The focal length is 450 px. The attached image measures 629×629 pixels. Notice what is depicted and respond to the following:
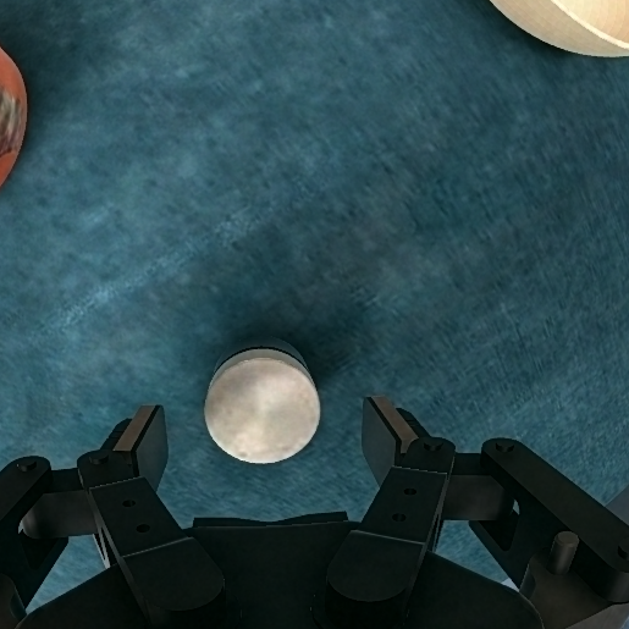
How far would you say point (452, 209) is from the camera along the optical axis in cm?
18.3

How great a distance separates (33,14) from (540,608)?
25.8 cm

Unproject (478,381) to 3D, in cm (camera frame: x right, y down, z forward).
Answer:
(7.6, 3.1, 20.1)

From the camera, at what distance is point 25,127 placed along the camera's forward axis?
0.493ft

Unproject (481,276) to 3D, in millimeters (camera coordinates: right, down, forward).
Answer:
(74, -16, 191)

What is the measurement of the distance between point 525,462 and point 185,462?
144mm

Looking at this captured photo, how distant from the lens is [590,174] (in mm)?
190

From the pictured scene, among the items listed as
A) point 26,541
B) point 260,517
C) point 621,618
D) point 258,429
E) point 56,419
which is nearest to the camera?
point 621,618

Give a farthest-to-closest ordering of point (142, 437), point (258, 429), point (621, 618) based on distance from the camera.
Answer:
point (258, 429)
point (142, 437)
point (621, 618)

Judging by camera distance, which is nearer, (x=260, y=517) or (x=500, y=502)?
(x=500, y=502)

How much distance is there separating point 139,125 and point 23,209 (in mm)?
62

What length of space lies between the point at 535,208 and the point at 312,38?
0.124 m

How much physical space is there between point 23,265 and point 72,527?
120mm

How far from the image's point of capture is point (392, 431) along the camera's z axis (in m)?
0.123

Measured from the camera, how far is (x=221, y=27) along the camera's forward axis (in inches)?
6.14

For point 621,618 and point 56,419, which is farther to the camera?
point 56,419

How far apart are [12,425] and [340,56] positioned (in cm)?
22.1

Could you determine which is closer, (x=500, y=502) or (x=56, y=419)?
(x=500, y=502)

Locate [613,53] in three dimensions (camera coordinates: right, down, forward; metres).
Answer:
(0.121, -0.098, 0.130)

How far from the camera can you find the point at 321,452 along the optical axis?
7.73 inches

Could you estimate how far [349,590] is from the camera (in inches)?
2.12

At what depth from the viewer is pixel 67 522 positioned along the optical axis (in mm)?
93

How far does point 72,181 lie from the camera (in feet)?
0.523
